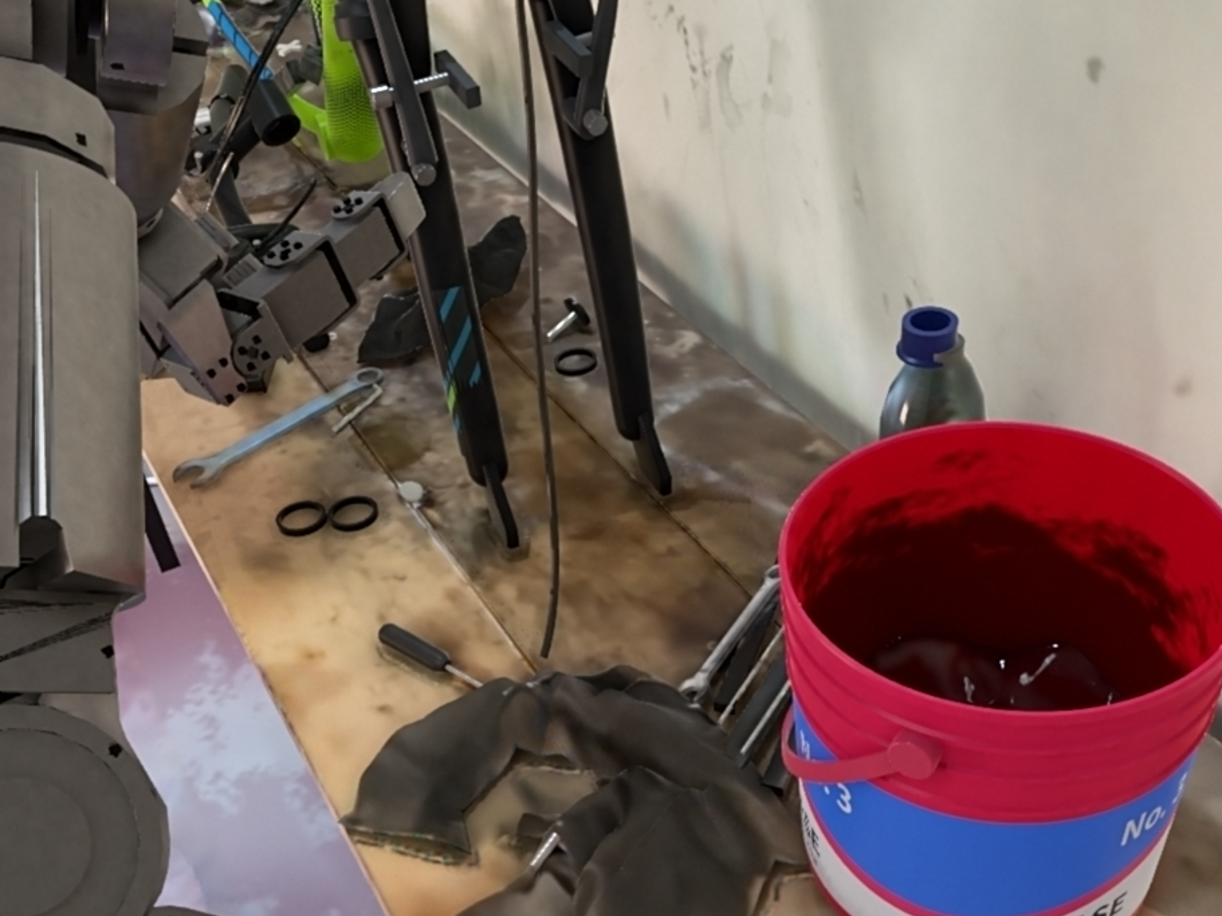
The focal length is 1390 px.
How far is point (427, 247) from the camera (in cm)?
84.9
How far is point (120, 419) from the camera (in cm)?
35.7
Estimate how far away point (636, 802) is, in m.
0.738
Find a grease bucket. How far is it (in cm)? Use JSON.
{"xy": [966, 698], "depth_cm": 74.9}
